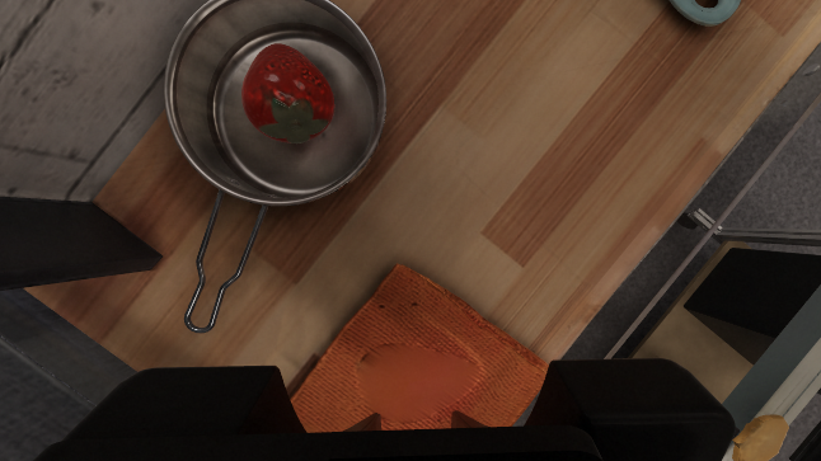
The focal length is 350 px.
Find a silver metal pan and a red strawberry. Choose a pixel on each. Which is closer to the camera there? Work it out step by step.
Silver metal pan: pixel (304, 177), depth: about 18.5 cm
Red strawberry: pixel (286, 103), depth: about 14.7 cm
Comparison: 14.7 < 18.5
Answer: red strawberry
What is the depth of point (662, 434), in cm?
4.3
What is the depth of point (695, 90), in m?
0.191
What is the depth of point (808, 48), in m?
0.192
